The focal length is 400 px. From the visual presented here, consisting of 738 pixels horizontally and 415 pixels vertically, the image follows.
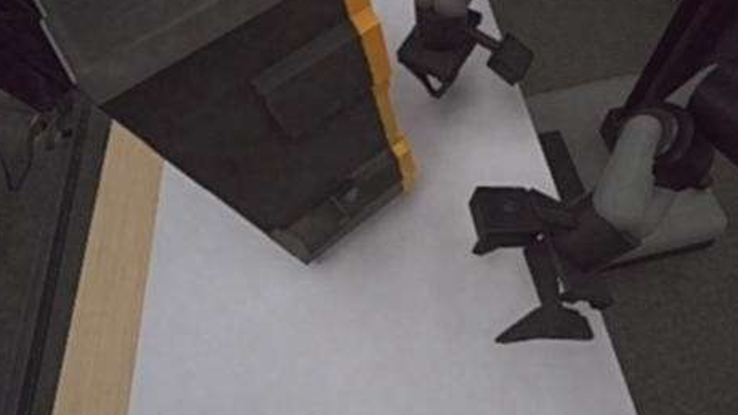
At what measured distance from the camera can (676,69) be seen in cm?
59.2

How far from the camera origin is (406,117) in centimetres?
54.6

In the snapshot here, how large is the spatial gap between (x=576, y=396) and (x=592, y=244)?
7.32 inches

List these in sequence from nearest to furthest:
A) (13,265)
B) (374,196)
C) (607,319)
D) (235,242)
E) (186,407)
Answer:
(374,196)
(186,407)
(235,242)
(607,319)
(13,265)

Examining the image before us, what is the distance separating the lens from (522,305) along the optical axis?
0.414 metres

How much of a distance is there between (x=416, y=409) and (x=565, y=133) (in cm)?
77.6

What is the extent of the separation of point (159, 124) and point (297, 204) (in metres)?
0.147

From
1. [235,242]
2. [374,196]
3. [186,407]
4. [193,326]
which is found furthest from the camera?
[235,242]

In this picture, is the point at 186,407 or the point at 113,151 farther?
the point at 113,151

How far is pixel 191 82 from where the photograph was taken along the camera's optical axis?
9.28 inches

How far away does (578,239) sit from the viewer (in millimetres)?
283

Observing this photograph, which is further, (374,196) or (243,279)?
(243,279)

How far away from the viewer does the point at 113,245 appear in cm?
59.0

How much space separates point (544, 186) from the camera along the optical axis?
0.460 metres

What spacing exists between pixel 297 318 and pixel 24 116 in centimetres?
163.3

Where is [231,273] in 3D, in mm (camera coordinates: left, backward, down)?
(149, -511, 75)

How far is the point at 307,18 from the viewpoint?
0.243m

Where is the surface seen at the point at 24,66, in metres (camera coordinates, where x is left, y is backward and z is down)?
(1.058, -1.494, -0.458)

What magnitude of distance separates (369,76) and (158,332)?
386 millimetres

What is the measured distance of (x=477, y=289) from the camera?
43.2cm

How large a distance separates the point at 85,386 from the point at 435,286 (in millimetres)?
403

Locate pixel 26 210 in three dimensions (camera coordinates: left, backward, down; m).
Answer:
(0.999, -1.435, 0.003)

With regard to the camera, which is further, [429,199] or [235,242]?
[235,242]
